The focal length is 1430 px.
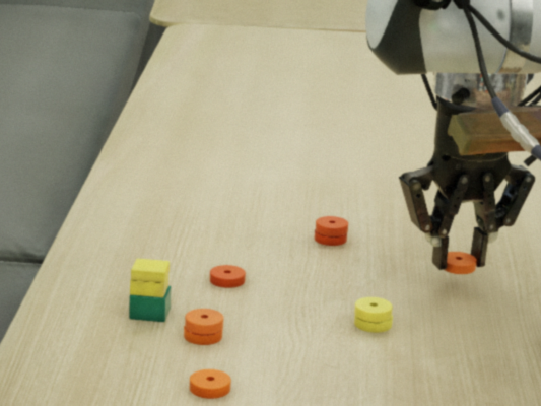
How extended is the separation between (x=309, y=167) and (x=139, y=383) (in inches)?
23.55

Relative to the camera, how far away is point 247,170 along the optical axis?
5.791 ft

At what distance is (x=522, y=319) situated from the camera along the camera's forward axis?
1398 millimetres

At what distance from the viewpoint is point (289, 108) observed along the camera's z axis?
6.614 ft

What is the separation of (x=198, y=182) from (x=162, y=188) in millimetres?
48

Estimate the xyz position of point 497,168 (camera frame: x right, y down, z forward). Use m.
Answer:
(0.225, -0.034, 1.417)

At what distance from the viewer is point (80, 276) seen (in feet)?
4.743

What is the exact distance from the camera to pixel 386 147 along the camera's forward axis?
187.0 centimetres

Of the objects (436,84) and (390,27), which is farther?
(436,84)

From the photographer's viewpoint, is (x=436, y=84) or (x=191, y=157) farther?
(x=191, y=157)

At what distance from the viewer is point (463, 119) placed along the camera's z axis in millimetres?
1307

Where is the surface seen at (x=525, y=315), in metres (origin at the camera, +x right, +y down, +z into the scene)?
(0.250, 0.110, 1.407)

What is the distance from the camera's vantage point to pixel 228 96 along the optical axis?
6.739 feet

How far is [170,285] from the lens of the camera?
1.435 m

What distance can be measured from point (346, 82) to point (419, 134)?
10.00 inches

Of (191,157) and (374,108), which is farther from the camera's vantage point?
(374,108)

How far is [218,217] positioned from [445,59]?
45.0 centimetres
